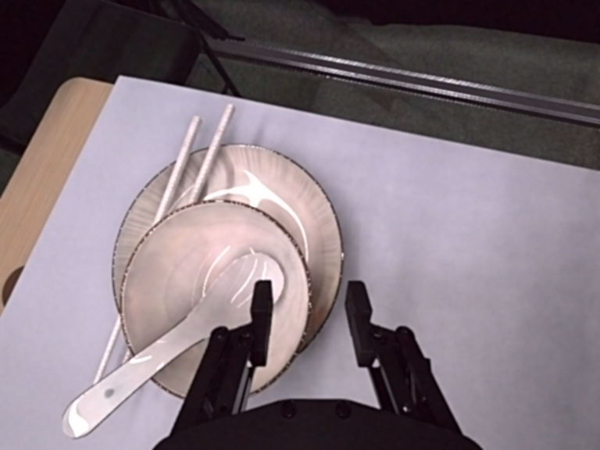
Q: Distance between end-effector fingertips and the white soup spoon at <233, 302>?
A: About 0.088 metres
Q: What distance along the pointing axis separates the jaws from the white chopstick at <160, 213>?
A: About 0.087 metres
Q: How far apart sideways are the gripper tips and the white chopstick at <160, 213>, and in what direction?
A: Left: 0.113 metres
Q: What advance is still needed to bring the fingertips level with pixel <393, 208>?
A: About 0.105 metres
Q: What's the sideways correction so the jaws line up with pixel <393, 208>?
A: Right: 0.074 metres
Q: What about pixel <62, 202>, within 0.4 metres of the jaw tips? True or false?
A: True
